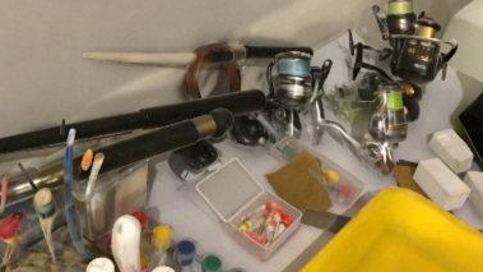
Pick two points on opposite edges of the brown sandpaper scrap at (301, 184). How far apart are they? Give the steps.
Physical size ≈ 6.9 cm
Opposite edges: (287, 163), (319, 210)
Size in pixels = √((319 - 287)² + (210 - 163)²) = 57 px
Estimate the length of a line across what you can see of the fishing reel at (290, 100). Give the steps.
Physical size ≈ 11.0 cm
Opposite edges: (282, 133), (303, 52)
Size in pixels = √((303 - 282)² + (133 - 52)²) = 84 px
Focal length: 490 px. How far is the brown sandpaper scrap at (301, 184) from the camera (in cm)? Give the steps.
Depth = focal length · physical size / size in pixels = 490 · 6.9 / 57 = 59.3 cm
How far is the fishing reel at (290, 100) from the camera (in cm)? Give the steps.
Depth = focal length · physical size / size in pixels = 490 · 11.0 / 84 = 64.2 cm
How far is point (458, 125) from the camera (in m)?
0.777
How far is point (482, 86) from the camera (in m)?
0.902
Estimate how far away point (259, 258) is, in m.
0.500
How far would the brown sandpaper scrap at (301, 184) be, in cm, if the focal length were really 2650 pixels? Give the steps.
Depth = focal length · physical size / size in pixels = 2650 · 6.9 / 57 = 320.8 cm
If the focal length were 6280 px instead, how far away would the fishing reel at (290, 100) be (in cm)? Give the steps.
Depth = focal length · physical size / size in pixels = 6280 · 11.0 / 84 = 822.4 cm
